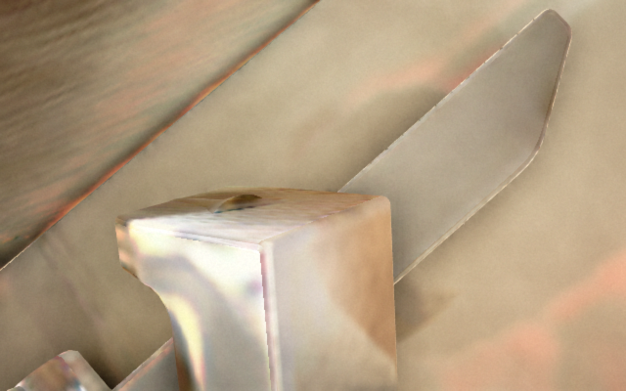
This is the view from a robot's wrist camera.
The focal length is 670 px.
camera-nearest of pixel [462, 329] and the beige flat bar at pixel [456, 138]:
beige flat bar at pixel [456, 138]
camera-nearest of pixel [508, 97] and pixel [524, 229]:
pixel [508, 97]
sensor-to-pixel [17, 144] distance (centimeters):
12.3
camera range to pixel [535, 143] (centimeters):
11.2
